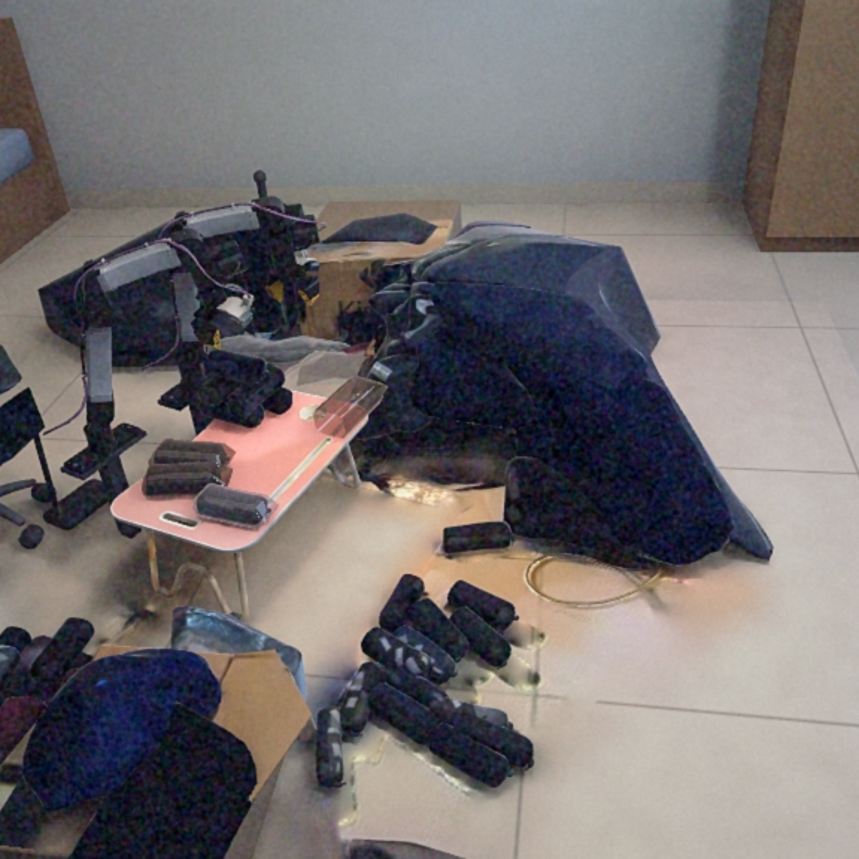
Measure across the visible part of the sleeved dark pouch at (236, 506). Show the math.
Physical span ≈ 17.7 cm
Opposite edges: (195, 497), (271, 514)
Span in the image = √((271 − 195)² + (514 − 497)²) = 78 px
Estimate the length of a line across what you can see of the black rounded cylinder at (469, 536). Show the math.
Physical span ≈ 16.6 cm
Opposite edges: (443, 539), (511, 533)
Span in the image = √((511 − 443)² + (539 − 533)²) = 68 px
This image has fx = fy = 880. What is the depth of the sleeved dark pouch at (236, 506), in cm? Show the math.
Depth = focal length × physical span / span in the image = 880 × 17.7 / 78 = 199.7 cm
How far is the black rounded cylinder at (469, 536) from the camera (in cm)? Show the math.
Depth = focal length × physical span / span in the image = 880 × 16.6 / 68 = 214.8 cm
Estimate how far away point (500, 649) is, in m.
1.85
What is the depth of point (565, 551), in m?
2.15
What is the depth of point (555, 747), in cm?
170.2
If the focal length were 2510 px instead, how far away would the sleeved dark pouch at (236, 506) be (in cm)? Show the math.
Depth = focal length × physical span / span in the image = 2510 × 17.7 / 78 = 569.6 cm
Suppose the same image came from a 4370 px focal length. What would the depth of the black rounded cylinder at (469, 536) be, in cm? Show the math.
Depth = focal length × physical span / span in the image = 4370 × 16.6 / 68 = 1066.8 cm
